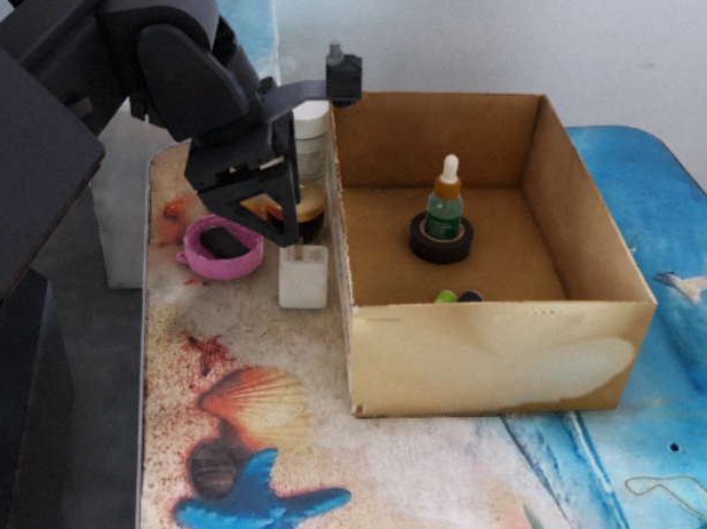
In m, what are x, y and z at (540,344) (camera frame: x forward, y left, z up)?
(0.588, -0.131, -0.056)

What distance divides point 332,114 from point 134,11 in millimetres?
245

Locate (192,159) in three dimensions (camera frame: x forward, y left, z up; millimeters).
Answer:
(595, 114, 75)

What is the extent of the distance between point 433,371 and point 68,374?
0.682 m

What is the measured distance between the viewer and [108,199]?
49.55 inches

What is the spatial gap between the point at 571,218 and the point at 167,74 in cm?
36.6

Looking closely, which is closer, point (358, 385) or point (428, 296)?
point (358, 385)

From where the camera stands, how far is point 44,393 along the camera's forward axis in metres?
0.962

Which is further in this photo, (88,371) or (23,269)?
(88,371)

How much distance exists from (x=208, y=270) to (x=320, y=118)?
170 millimetres

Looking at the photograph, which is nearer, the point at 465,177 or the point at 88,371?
the point at 465,177

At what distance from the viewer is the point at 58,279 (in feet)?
4.542

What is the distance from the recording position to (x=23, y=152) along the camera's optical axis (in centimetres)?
40.4

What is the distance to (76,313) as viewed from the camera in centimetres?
132.5

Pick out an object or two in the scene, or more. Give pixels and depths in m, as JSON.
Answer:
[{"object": "green dropper bottle", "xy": [449, 218], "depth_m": 0.739}, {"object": "white charger plug", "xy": [302, 266], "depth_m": 0.676}, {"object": "black tape roll", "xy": [420, 241], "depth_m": 0.747}]

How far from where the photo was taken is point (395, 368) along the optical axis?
0.592m

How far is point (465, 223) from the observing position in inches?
30.34

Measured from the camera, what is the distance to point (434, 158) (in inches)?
32.37
